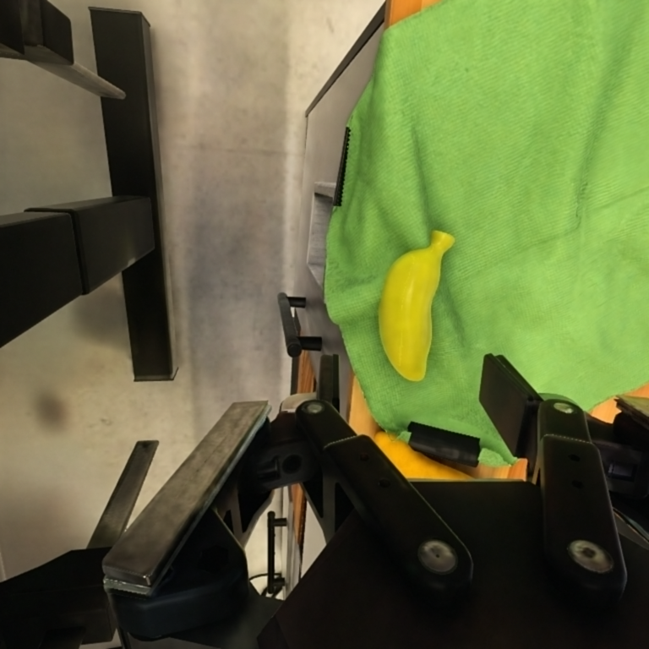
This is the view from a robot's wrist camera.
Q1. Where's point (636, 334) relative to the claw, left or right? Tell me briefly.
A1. Hmm, right.

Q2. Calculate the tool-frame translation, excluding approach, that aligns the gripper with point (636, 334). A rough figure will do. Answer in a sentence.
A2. It's 0.19m right and 0.04m down in the gripper's frame.

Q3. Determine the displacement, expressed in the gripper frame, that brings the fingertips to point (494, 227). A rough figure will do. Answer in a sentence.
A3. It needs 0.07m right, 0.04m up and 0.11m forward.

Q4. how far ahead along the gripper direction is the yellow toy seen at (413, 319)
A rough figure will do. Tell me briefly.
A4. Around 0.07m forward.

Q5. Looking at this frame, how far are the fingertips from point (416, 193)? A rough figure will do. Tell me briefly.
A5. 0.11m in a straight line.

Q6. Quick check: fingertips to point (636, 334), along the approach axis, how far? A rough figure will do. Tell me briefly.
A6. Estimated 0.13m.

